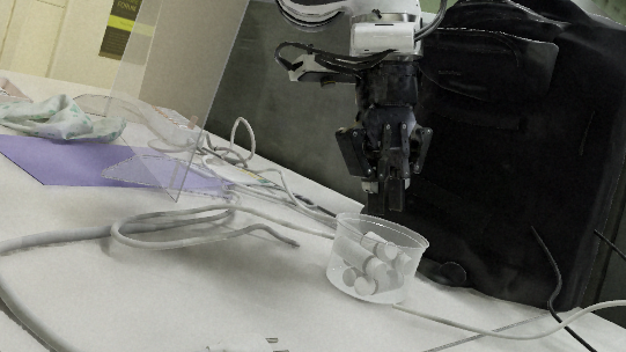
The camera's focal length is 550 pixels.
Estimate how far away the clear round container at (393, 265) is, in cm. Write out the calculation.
Real span ≈ 10.2 cm
Opposite edges: (332, 245), (415, 273)
Span in pixels = sqrt((415 - 332)^2 + (273 - 245)^2) = 88 px
Depth = focal length * real span / span in pixels = 550 * 10.2 / 88 = 63.8 cm
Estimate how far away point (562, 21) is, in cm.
82.7
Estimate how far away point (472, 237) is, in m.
0.780
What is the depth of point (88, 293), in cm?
47.2
